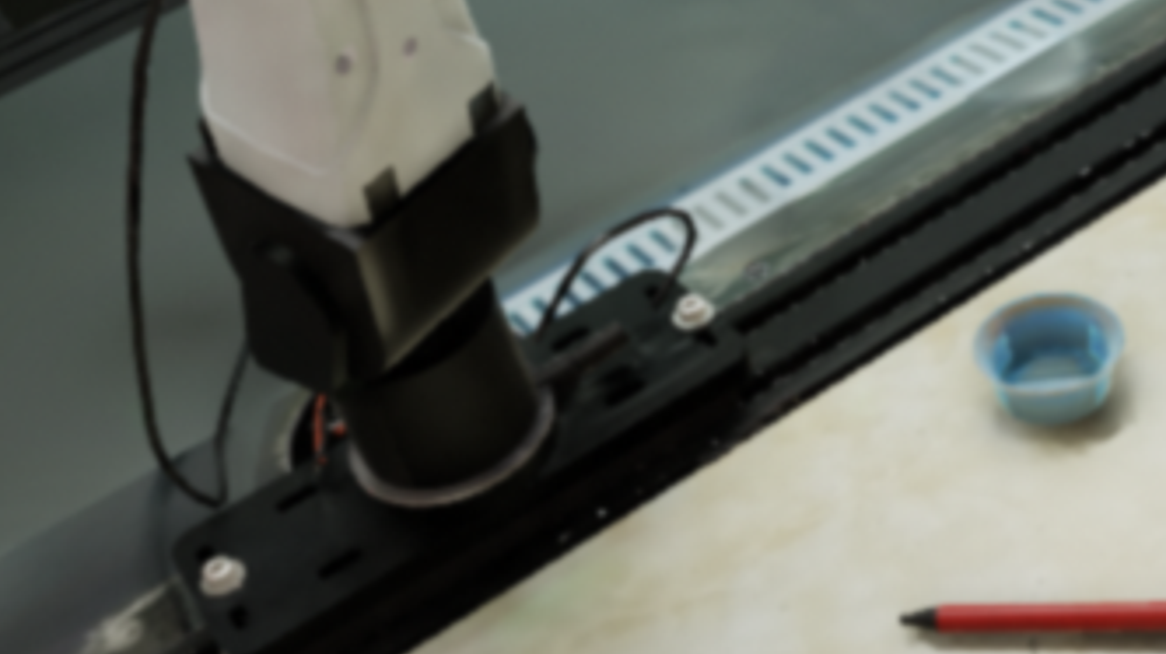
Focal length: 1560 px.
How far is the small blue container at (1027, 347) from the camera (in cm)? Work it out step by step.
Real size: about 4.5 cm
Opposite edges: (973, 358), (1116, 358)
Apparent size = 1116 - 973 = 143 px
Depth = focal length * real size / apparent size = 1560 * 4.5 / 143 = 49.1 cm
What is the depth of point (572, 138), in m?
0.686
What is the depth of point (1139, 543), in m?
0.465
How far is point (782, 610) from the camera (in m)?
0.479
